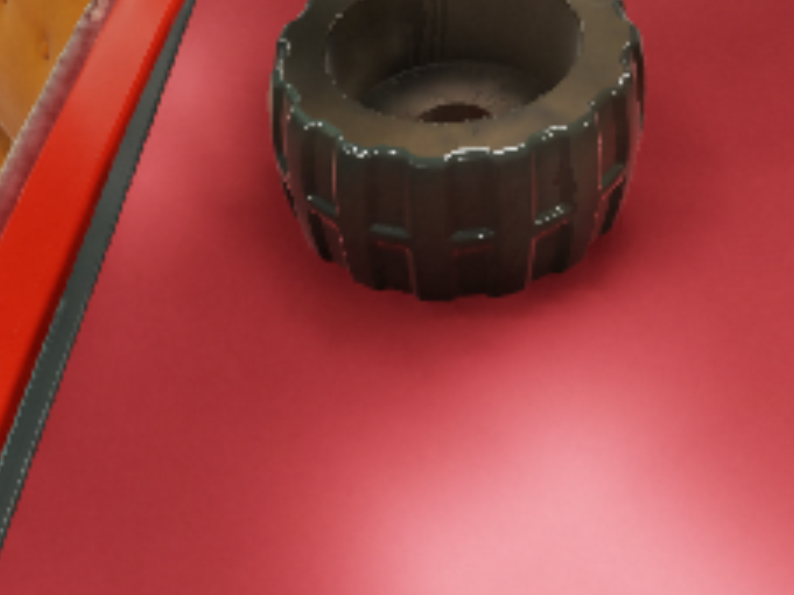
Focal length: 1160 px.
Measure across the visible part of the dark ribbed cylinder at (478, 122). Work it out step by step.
True size ~ 5.8 cm
Edge pixels: (269, 122), (643, 122)
Apparent size = 643 - 269 = 374 px
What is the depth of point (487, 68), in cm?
20.5
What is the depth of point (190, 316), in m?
0.195
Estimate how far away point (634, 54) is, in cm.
17.7
